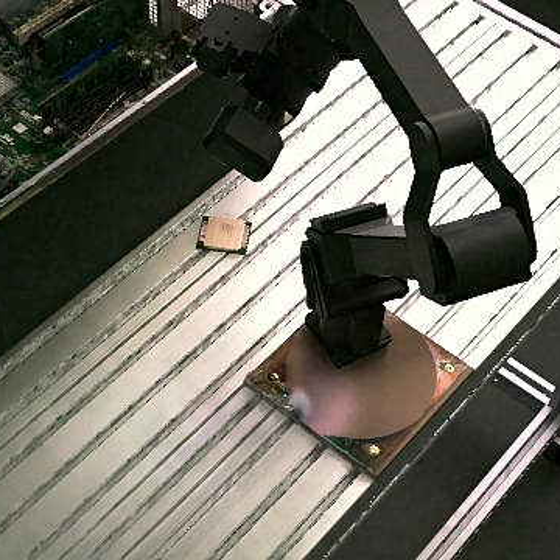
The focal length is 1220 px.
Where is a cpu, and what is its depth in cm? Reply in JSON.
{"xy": [231, 235], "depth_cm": 127.4}
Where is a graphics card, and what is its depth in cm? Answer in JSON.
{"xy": [100, 28], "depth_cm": 137.4}
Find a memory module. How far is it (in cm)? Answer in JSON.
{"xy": [119, 59], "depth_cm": 137.1}
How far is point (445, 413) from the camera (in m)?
1.198
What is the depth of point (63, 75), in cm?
136.2
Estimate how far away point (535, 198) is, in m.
1.348
